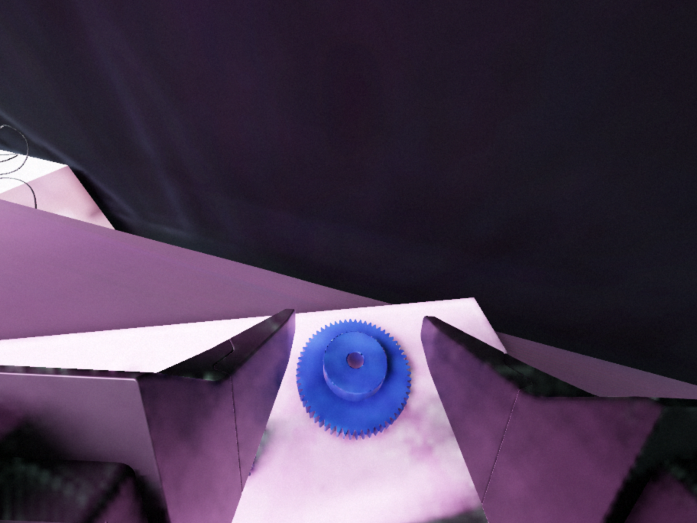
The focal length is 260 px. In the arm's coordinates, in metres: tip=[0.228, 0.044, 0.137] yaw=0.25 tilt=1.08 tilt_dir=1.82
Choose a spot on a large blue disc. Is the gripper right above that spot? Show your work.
Large blue disc: at (348, 400)
Where the gripper would land: (349, 375)
Error right in the picture ≈ -0.001 m
Error up in the picture ≈ -0.017 m
Picture right, in the arm's axes = (cos(yaw), sin(yaw)) = (cos(0.25), sin(0.25)) = (0.969, 0.247)
Picture up, in the arm's axes = (-sin(yaw), cos(yaw)) = (-0.247, 0.969)
Move = error right × picture right + error up × picture up = -0.001 × (0.969, 0.247) + (-0.017) × (-0.247, 0.969) = (0.003, -0.017) m
Target = tip + move = (0.228, 0.044) + (0.003, -0.017) = (0.231, 0.027) m
Length of the move = √(0.003² + (-0.017)²) = 0.017 m
Lined up (within 0.02 m)? 0.017 < 0.02, so yes
